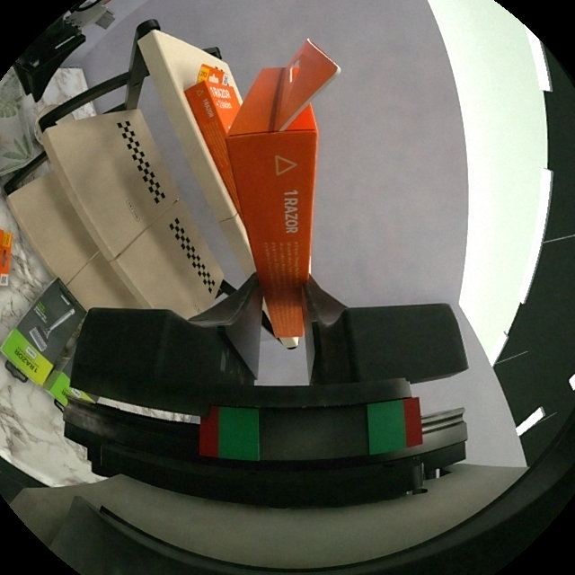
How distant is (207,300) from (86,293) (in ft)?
0.924

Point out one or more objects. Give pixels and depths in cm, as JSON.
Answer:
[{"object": "orange shaving razor box", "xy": [271, 156], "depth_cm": 5.9}]

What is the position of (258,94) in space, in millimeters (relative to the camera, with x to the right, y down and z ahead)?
(-11, -72, 71)

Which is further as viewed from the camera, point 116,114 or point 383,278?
point 383,278

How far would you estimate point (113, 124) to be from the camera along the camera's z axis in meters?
0.282

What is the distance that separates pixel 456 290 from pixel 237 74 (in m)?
0.895

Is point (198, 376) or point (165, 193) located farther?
point (165, 193)

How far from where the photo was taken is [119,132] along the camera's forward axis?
299mm

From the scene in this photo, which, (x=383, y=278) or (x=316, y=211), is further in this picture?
(x=383, y=278)

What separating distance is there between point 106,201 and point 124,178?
0.216 ft

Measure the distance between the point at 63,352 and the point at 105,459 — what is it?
53.6 centimetres

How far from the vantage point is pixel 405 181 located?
20.19 inches

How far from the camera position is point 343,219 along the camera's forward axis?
23.51 inches

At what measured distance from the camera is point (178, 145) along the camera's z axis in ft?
1.661

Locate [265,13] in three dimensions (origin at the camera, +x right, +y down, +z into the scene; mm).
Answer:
(-48, -603, 289)

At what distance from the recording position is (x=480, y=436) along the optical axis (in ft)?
1.254

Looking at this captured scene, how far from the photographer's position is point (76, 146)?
215mm

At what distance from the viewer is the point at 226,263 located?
715mm
